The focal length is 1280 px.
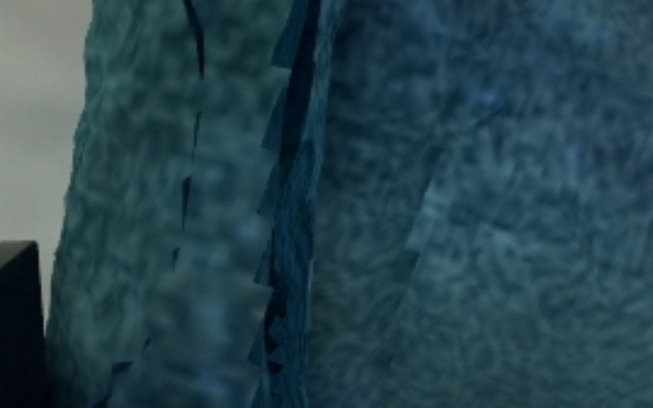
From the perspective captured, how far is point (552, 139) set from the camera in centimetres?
13.2

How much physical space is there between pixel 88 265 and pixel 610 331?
58 mm

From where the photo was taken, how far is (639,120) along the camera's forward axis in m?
0.132

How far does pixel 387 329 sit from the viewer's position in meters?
0.150

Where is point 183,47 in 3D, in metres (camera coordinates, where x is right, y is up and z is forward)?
(-0.011, 0.013, 0.104)

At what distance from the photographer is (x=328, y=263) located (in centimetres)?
14.2

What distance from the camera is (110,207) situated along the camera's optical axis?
111mm

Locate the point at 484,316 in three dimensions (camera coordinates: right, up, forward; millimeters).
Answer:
(18, -13, 143)

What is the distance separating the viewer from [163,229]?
10.8 cm

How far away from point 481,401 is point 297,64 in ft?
0.155

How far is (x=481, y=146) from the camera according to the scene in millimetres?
133

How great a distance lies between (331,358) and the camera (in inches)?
5.97

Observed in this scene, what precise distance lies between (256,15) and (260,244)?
0.060ft

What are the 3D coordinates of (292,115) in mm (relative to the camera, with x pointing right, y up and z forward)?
(-3, 9, 132)

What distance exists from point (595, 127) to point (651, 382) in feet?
0.100

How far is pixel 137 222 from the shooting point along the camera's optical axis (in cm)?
10.9
